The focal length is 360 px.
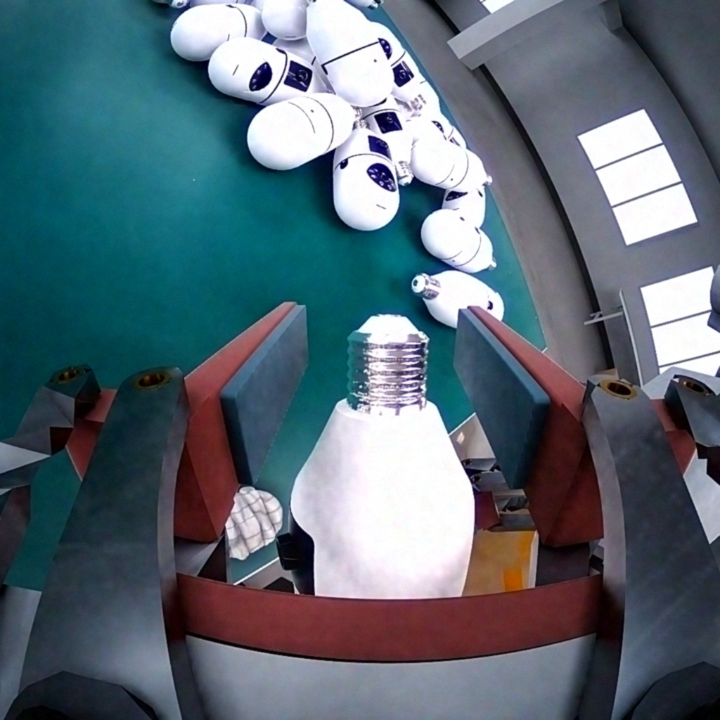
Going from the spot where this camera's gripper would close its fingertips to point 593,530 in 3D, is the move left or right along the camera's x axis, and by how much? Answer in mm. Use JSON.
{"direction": "right", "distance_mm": 31}

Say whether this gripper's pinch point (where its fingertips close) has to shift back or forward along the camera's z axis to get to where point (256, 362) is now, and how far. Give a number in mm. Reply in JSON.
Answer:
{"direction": "back", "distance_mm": 47}

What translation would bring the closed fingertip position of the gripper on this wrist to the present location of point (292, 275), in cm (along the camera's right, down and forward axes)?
(-6.4, -6.3, 18.0)

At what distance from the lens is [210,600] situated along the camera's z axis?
0.80 inches

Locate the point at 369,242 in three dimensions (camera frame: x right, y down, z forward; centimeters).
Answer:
(1.0, -12.7, 37.2)

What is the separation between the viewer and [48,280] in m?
0.158

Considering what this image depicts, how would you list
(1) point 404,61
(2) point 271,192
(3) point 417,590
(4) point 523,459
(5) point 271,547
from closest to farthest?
(4) point 523,459, (3) point 417,590, (5) point 271,547, (2) point 271,192, (1) point 404,61

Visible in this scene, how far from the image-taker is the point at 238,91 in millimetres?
258

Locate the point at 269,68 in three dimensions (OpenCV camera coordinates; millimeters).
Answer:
(-87, -279, 253)

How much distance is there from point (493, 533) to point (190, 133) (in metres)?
1.276

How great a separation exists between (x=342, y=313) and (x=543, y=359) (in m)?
0.267

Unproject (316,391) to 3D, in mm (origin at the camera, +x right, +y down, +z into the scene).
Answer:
(-35, 25, 285)

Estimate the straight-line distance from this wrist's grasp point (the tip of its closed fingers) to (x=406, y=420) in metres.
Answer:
0.030

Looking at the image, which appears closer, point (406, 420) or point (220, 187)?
point (406, 420)

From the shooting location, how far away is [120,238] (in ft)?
0.644

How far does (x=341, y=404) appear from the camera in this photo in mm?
109

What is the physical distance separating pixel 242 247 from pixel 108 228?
0.108 meters

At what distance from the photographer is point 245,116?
0.290 m

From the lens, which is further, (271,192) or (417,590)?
(271,192)

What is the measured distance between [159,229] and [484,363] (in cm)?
24.2

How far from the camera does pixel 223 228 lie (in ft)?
0.837

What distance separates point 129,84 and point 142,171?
11.2 centimetres

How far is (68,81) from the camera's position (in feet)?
0.532

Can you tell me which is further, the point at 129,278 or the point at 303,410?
the point at 303,410

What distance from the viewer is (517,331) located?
61.0 cm

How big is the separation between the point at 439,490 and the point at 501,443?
0.034m

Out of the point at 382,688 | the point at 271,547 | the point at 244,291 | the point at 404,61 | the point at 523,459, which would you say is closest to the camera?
the point at 382,688
